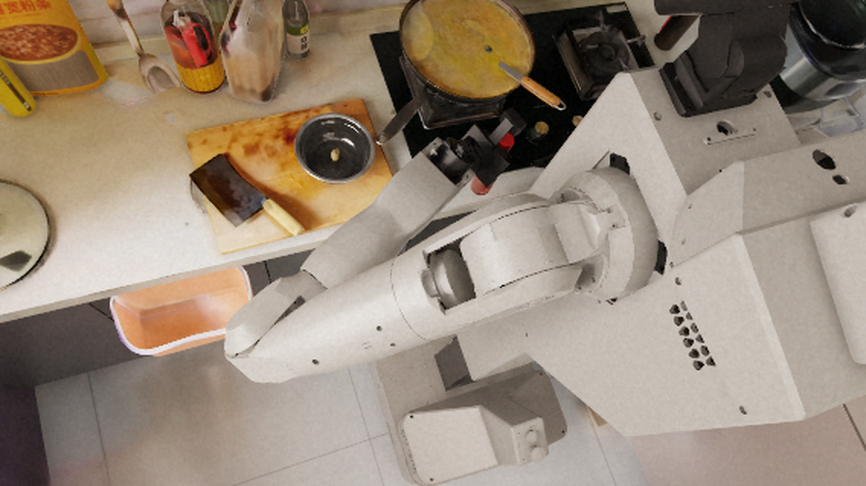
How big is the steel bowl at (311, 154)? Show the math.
True span ≈ 17.7 cm
Opposite edges: (294, 148), (375, 148)
Apparent span = 375 - 294 = 81 px
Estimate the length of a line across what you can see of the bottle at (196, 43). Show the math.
True span ≈ 9.9 cm
Opposite edges: (171, 52), (215, 38)
Apparent span = √((215 - 171)² + (52 - 38)²) = 46 px
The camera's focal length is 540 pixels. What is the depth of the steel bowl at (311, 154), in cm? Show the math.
Distance = focal length × true span / apparent span = 540 × 17.7 / 81 = 118.0 cm
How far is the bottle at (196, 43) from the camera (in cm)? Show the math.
Distance = focal length × true span / apparent span = 540 × 9.9 / 46 = 116.2 cm
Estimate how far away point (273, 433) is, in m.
1.812
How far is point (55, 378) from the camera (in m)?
1.649
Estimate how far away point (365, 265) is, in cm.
83.6
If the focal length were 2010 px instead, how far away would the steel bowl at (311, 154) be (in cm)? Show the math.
Distance = focal length × true span / apparent span = 2010 × 17.7 / 81 = 439.2 cm
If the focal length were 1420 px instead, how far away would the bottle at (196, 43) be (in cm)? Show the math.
Distance = focal length × true span / apparent span = 1420 × 9.9 / 46 = 305.6 cm
